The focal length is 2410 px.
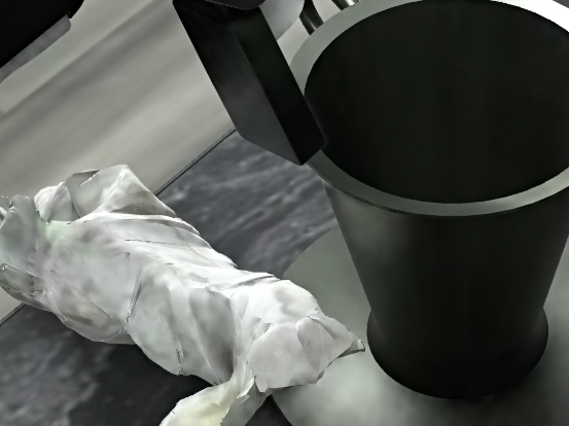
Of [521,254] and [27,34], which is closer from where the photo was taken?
[27,34]

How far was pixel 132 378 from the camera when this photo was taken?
21.99 inches

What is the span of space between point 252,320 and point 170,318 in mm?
21

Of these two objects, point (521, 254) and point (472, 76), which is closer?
point (521, 254)

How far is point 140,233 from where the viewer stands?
0.533 meters

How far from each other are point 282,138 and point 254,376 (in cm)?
5.1

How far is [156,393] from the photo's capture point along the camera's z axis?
55.5cm

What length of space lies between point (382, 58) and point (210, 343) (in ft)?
0.240

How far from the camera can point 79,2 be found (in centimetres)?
42.8

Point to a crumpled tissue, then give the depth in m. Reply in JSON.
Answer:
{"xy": [177, 308], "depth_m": 0.521}

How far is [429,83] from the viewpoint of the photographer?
538 mm

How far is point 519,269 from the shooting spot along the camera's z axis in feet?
1.663

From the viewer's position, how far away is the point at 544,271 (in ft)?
1.695

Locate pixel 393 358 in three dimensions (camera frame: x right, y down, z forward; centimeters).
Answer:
(2.5, 3.3, 54.5)

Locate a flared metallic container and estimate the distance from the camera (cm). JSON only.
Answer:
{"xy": [416, 100], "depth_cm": 53.9}

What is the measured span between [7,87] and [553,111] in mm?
1417

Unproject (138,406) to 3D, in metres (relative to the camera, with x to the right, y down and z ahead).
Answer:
(-0.033, 0.044, 0.552)

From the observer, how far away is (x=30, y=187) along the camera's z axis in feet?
6.019
